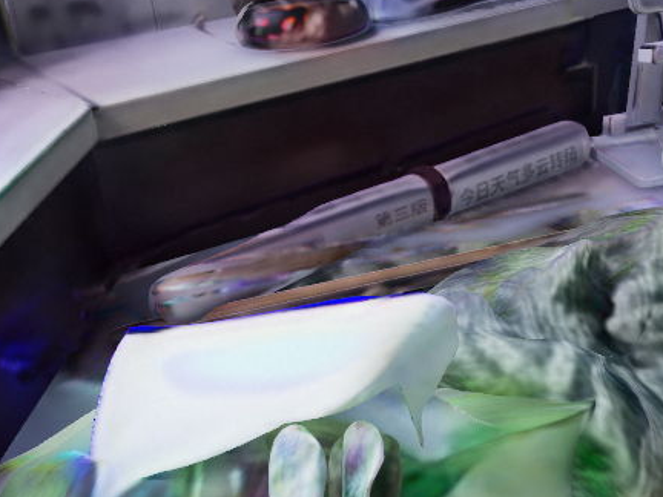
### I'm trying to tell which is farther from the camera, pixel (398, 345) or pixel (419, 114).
pixel (419, 114)

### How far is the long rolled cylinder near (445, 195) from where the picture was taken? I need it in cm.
49.6 cm

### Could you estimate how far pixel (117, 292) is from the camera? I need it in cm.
46.6 cm

